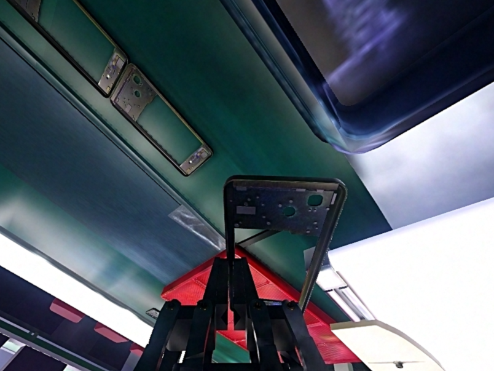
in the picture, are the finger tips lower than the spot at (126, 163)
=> Yes.
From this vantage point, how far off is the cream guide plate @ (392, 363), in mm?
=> 337 millimetres or so.
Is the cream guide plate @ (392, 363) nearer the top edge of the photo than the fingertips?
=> No.
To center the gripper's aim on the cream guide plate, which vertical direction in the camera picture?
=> Looks like down.
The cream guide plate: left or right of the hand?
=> The cream guide plate? right.
